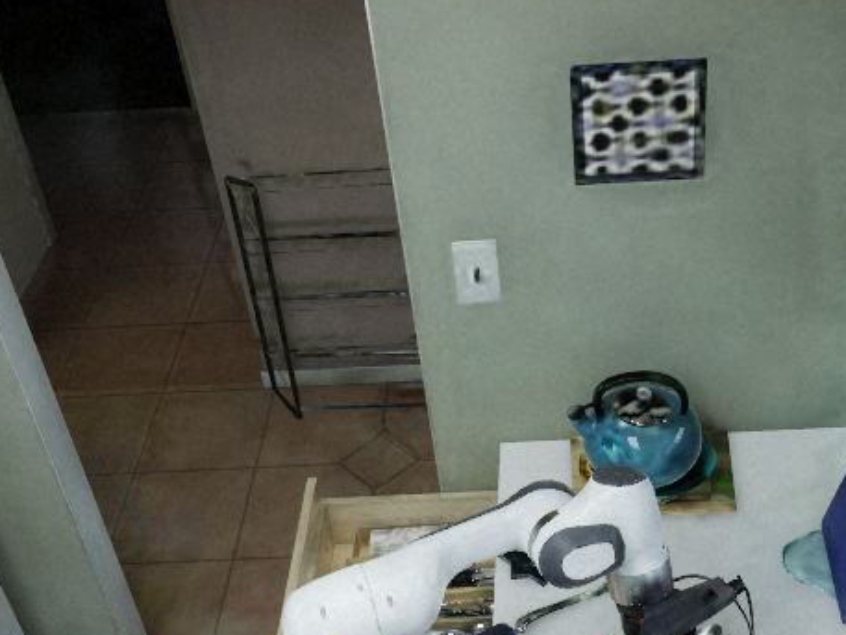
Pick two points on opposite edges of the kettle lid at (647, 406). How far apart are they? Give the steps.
Real size ≈ 9.7 cm
Endpoints: (613, 406), (669, 406)
Apparent size = 669 - 613 = 56 px
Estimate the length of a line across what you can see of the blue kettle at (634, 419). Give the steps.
Real size ≈ 20.8 cm
Endpoints: (614, 376), (665, 484)
Apparent size = √((665 - 614)² + (484 - 376)²) = 119 px
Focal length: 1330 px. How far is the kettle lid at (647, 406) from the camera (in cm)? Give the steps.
Distance from the camera = focal length × real size / apparent size = 1330 × 9.7 / 56 = 230.4 cm
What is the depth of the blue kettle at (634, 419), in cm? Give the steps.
Distance from the camera = focal length × real size / apparent size = 1330 × 20.8 / 119 = 232.5 cm
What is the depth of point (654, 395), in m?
2.288
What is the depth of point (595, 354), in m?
2.328
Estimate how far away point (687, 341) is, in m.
2.312
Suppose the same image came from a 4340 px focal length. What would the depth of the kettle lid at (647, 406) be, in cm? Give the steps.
Distance from the camera = focal length × real size / apparent size = 4340 × 9.7 / 56 = 751.8 cm
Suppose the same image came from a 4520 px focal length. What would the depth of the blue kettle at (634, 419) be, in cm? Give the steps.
Distance from the camera = focal length × real size / apparent size = 4520 × 20.8 / 119 = 790.1 cm
